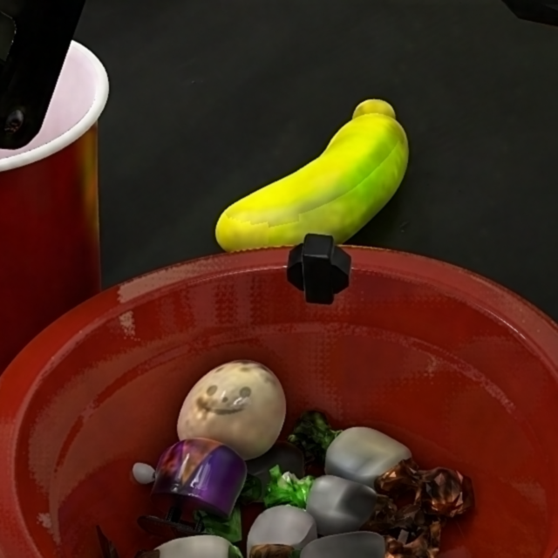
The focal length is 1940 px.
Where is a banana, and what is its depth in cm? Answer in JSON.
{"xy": [370, 183], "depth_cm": 65.2}
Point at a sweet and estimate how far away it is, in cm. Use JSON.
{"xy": [346, 455], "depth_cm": 56.5}
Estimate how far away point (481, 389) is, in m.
0.555
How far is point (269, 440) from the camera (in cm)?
55.8
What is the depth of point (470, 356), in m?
0.558
